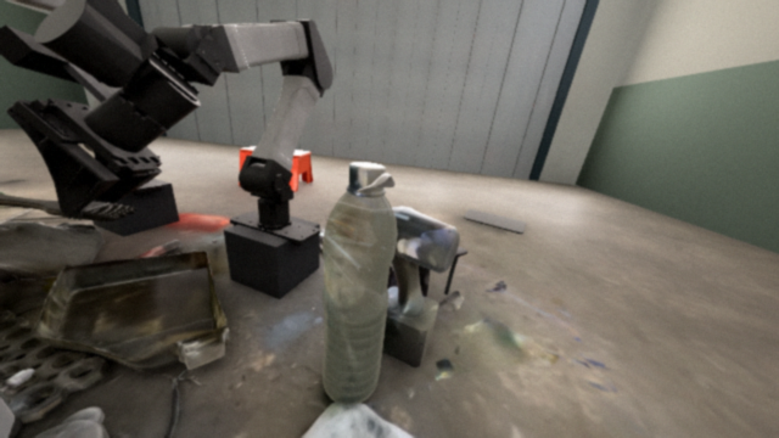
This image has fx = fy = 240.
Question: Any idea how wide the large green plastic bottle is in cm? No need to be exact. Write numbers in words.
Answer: Eight centimetres

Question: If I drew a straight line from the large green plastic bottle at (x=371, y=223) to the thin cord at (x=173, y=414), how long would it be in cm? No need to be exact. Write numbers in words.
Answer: Thirty-five centimetres

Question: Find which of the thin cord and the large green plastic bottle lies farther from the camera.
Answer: The thin cord

